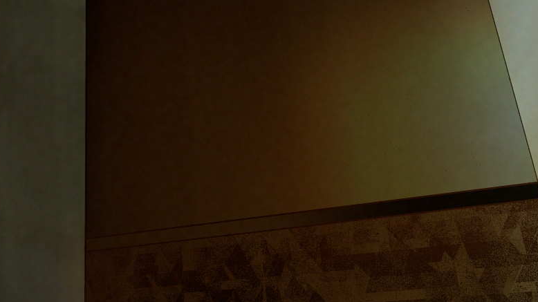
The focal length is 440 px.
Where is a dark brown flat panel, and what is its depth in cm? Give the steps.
Pixel: (212, 32)
Endpoints: (87, 85), (510, 84)
Size in pixels = sqrt((510 - 87)^2 + (85 - 84)^2) = 423 px
Physical size ≈ 52.6 cm
Distance = focal length * physical size / size in pixels = 440 * 52.6 / 423 = 54.7 cm
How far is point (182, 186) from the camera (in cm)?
54.2
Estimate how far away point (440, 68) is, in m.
0.485
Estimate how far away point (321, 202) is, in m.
0.489
